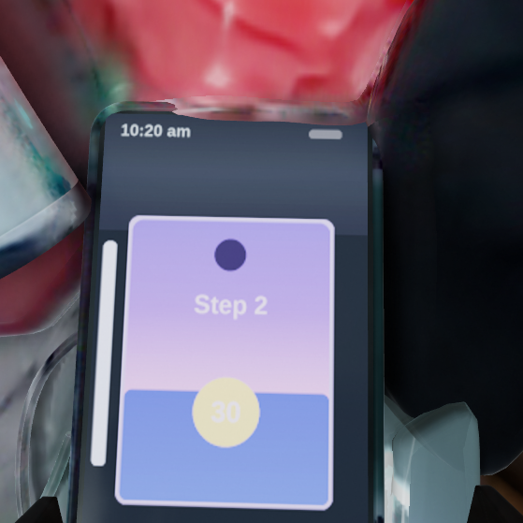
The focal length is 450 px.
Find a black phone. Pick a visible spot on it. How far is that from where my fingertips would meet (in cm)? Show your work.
Where the fingertips would meet: pixel (265, 508), depth ≈ 9.8 cm
Black phone: pixel (244, 221), depth ≈ 12.0 cm
Ahead = object depth - fingertip depth = 12.0 - 9.8 = 2.2 cm
Right of the fingertips ≈ -0.6 cm
Down from the fingertips ≈ -6.2 cm
Straight-line distance = √(ahead² + right² + down²) = √(2.2² + (-0.6)² + (-6.2)²) = 6.6 cm
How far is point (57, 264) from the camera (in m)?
0.124
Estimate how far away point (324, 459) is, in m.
0.114
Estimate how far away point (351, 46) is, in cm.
11.3
